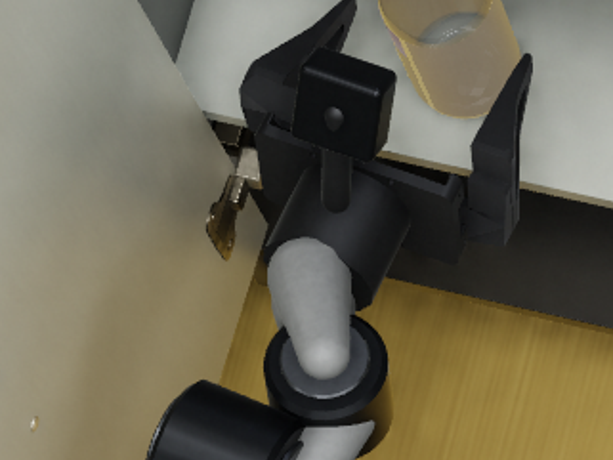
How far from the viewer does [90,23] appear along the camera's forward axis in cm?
241.2

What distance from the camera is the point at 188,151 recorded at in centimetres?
262.4

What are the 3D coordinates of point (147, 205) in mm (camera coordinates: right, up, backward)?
(-77, 12, -2577)

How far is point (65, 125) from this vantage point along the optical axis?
2.41m

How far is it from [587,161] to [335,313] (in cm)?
21.0

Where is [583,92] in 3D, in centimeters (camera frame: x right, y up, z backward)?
(13.6, 6.8, -262.0)

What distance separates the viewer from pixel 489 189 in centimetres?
251.4

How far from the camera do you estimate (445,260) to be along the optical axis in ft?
8.35

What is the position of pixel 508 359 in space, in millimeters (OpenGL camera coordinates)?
(110, -70, -2888)

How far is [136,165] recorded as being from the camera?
254.1 cm

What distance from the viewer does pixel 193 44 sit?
266.1cm

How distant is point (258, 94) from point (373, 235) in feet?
0.30

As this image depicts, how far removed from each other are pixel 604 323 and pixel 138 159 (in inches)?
13.34

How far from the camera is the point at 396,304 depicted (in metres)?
2.91

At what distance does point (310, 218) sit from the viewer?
8.185ft
